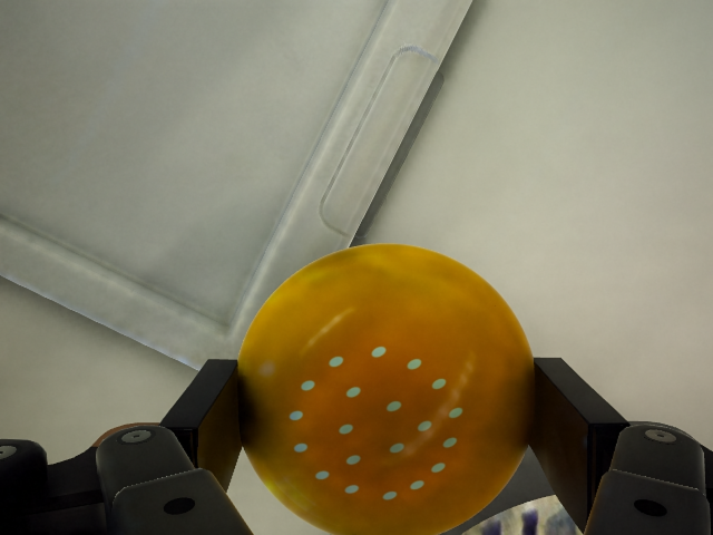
Q1. What is the depth value of the orange toy @ 413,399 (centimeters)? Format: JSON
A1. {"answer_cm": 11.9}

Q2. camera-to-surface at 513,108 minus camera-to-surface at 223,466 (centimeters)? Format: JSON
A2. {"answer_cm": 8.3}

Q3. How do the surface at 355,93 and the surface at 514,327 compare, which is closer to the camera? Format: JSON
A3. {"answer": "surface at 514,327"}

Q4. I want the one farther from the camera, the surface at 5,253 or the surface at 264,327. Format: JSON
A4. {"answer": "surface at 5,253"}

